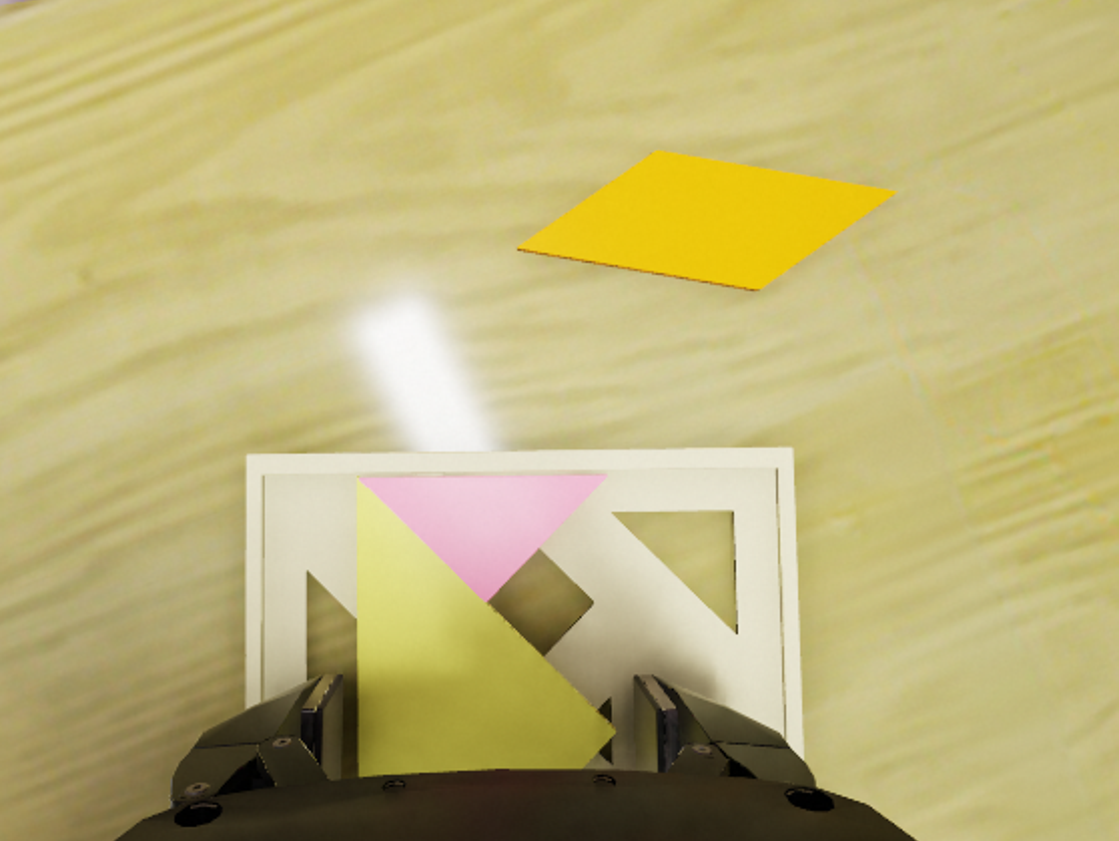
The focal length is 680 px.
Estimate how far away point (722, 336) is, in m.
0.169
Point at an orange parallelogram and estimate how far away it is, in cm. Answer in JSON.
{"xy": [672, 231], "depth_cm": 16.8}
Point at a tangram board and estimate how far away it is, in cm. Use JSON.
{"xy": [753, 659], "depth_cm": 16.3}
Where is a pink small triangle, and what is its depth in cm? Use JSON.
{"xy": [468, 530], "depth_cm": 16.2}
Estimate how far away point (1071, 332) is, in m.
0.169
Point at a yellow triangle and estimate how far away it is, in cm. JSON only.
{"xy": [472, 671], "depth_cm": 16.0}
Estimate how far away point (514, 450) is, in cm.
16.7
